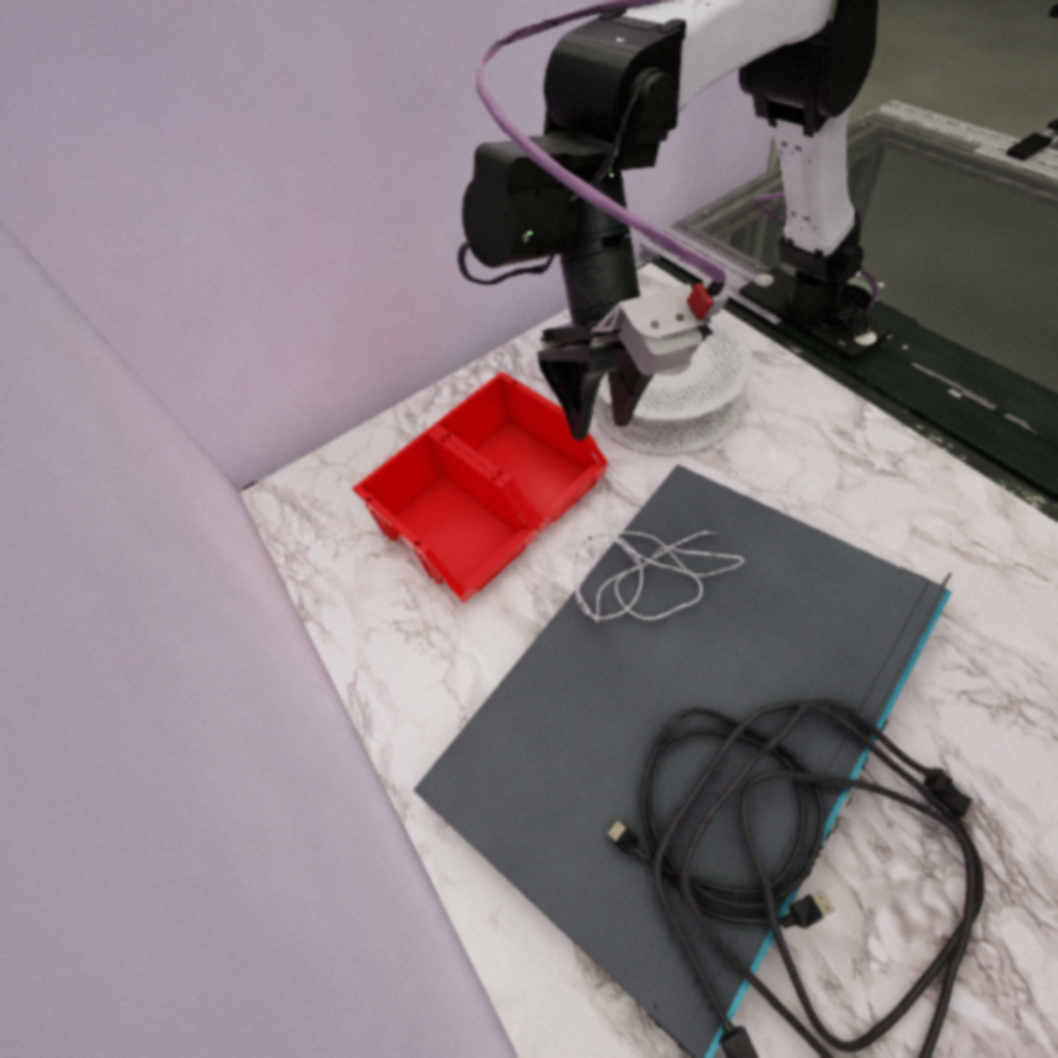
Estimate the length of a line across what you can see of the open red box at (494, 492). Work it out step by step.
True size ≈ 18.9 cm
Opposite edges: (432, 424), (535, 537)
Size in pixels = √((535 - 432)² + (537 - 424)²) = 153 px
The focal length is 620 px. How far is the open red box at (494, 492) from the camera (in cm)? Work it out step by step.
Depth = focal length × true size / size in pixels = 620 × 18.9 / 153 = 76.6 cm
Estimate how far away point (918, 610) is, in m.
0.568
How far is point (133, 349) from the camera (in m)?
0.680
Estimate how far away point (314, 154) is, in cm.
66.4
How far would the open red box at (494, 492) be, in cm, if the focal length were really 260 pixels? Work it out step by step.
Depth = focal length × true size / size in pixels = 260 × 18.9 / 153 = 32.1 cm
